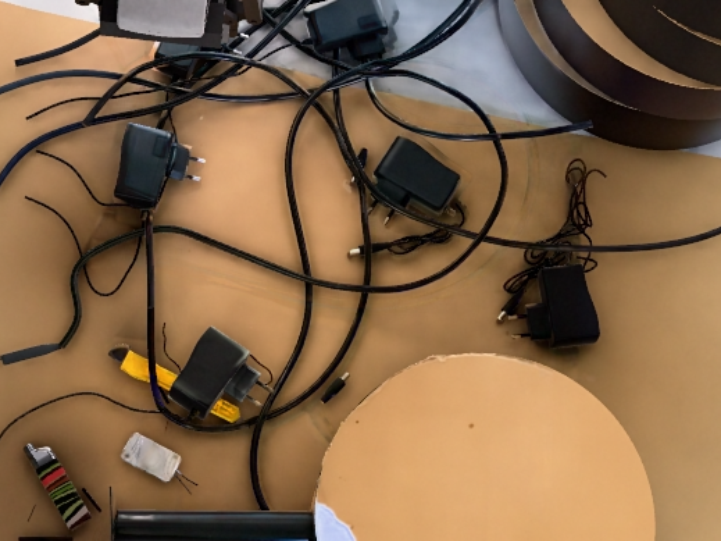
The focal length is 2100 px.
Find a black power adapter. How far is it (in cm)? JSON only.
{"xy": [398, 166], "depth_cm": 200.1}
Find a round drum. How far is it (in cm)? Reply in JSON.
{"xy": [643, 75], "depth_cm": 192.0}
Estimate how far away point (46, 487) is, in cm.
189.9
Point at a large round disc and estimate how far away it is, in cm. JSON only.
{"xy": [482, 480], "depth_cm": 187.0}
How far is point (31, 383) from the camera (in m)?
1.936
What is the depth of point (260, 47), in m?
2.030
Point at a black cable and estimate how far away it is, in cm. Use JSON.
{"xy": [150, 305], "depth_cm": 193.6}
